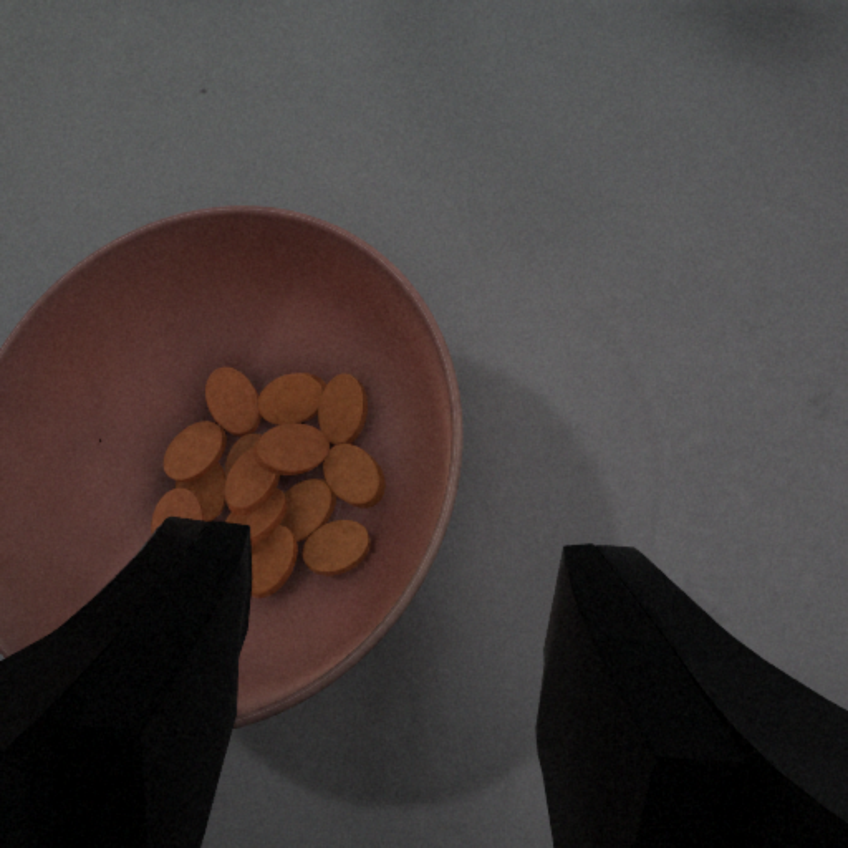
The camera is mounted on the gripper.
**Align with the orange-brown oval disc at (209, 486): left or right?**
left

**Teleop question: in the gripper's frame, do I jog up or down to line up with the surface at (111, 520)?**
down

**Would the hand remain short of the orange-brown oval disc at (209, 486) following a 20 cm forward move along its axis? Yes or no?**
no

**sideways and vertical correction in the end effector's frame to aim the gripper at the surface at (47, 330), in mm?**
left: 101 mm, then up: 15 mm

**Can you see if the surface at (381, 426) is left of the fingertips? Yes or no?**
yes

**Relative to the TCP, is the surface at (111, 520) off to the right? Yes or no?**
no

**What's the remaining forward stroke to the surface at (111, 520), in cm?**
10.0 cm

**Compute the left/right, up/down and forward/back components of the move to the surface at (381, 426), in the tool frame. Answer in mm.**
left: 11 mm, then down: 17 mm, then forward: 112 mm

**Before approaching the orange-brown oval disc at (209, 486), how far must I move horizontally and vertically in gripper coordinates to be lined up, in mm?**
left: 64 mm, then down: 37 mm

